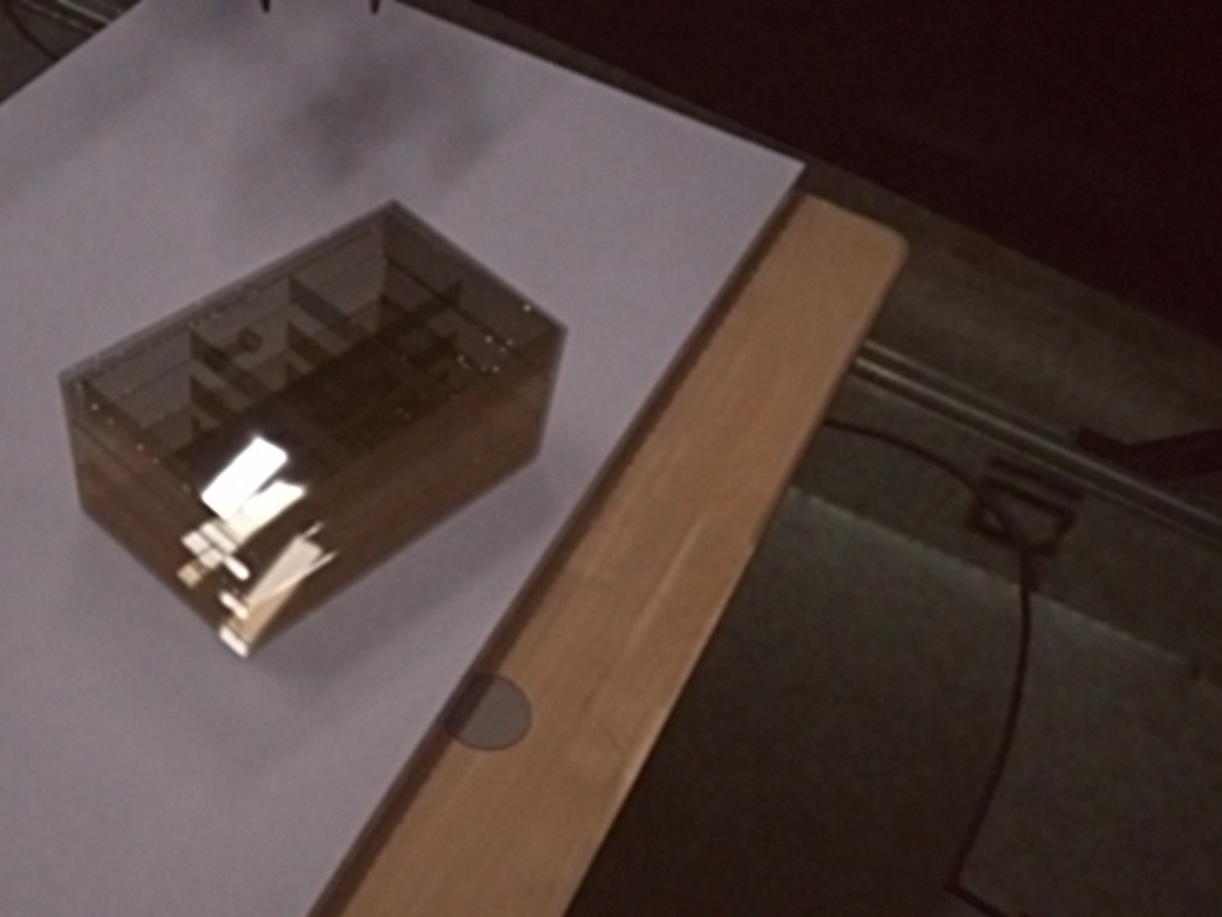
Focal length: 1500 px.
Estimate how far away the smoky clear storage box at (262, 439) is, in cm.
82.1
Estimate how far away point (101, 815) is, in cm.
71.9
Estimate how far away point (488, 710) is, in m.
0.81
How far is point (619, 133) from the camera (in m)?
1.11
